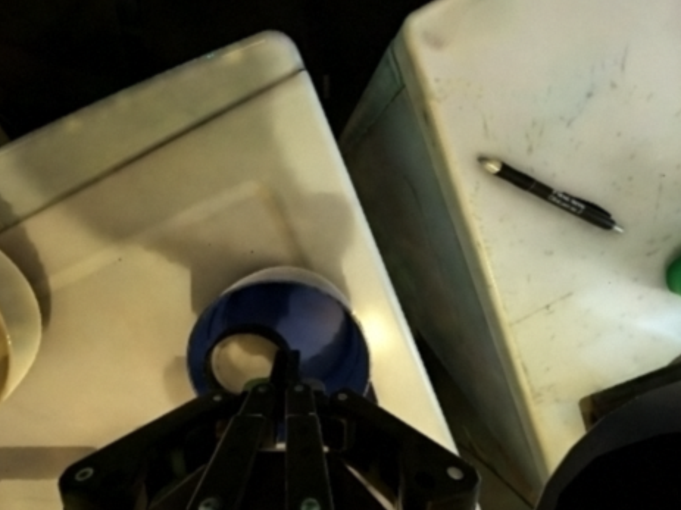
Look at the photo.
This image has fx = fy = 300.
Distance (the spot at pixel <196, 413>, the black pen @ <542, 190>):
30.3 cm
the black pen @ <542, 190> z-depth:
28.1 cm
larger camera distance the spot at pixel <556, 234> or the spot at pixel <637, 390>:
The spot at pixel <637, 390>
